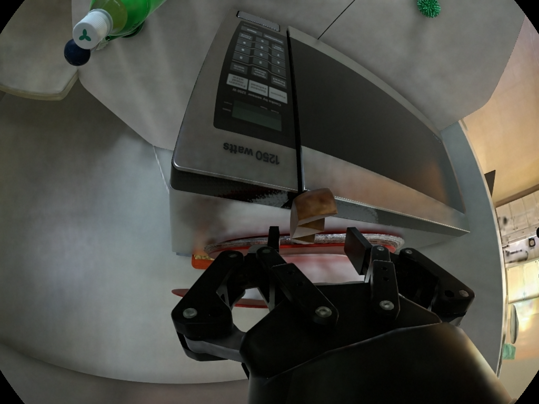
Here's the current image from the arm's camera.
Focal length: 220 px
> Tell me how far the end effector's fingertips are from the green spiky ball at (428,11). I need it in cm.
37.2cm
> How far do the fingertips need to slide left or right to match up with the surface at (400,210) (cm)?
10.3cm right
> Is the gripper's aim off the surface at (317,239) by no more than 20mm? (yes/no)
no
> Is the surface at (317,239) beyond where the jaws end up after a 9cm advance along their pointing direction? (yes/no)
no
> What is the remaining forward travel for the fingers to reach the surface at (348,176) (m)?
0.023m
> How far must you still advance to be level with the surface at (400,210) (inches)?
1.5in
